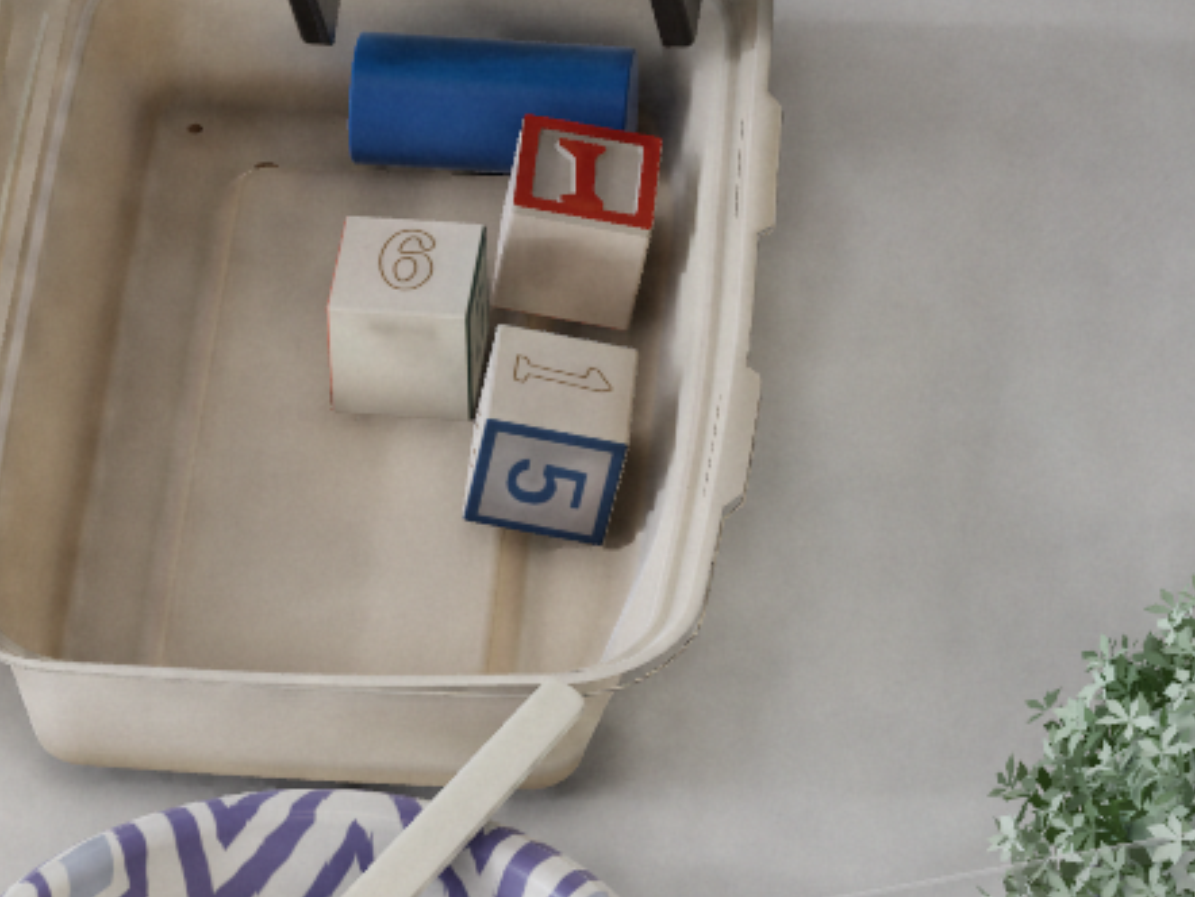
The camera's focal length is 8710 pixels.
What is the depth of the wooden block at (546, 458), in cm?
179.5
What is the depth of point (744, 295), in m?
1.795
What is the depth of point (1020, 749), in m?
1.759
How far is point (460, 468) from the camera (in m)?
1.817
